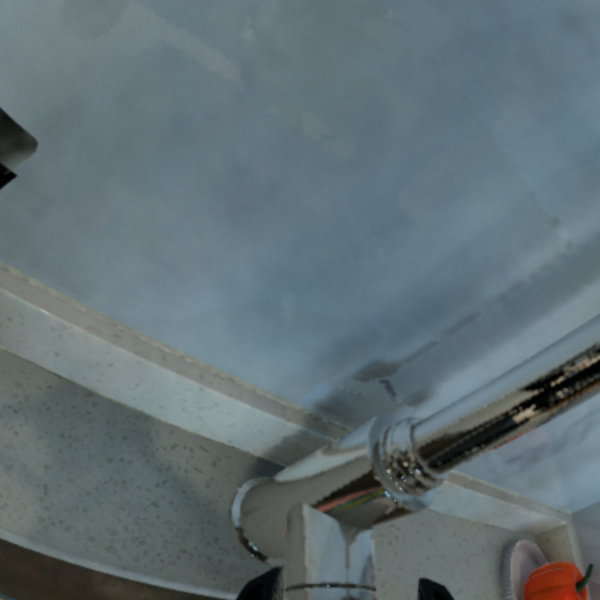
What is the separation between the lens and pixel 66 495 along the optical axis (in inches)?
6.52

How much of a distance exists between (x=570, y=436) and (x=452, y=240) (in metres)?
0.20

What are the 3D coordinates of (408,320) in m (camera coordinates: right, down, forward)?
(0.046, 0.009, 0.184)

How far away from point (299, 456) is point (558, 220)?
0.615ft

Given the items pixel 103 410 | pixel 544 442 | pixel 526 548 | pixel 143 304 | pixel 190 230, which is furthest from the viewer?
pixel 526 548

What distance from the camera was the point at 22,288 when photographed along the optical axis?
0.549 ft

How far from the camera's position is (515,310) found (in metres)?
0.18

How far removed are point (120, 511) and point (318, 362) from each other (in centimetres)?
11.9

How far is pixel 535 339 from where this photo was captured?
0.19 m

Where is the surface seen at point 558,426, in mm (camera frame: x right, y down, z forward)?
(169, 80, 244)

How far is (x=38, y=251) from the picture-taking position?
6.39 inches

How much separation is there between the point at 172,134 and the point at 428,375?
159 mm

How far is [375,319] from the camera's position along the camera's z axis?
18.4 centimetres

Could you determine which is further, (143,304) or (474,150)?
(143,304)

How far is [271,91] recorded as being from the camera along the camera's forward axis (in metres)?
0.12

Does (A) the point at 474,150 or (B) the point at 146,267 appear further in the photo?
(B) the point at 146,267

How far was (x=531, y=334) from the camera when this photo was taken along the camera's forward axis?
0.19 meters
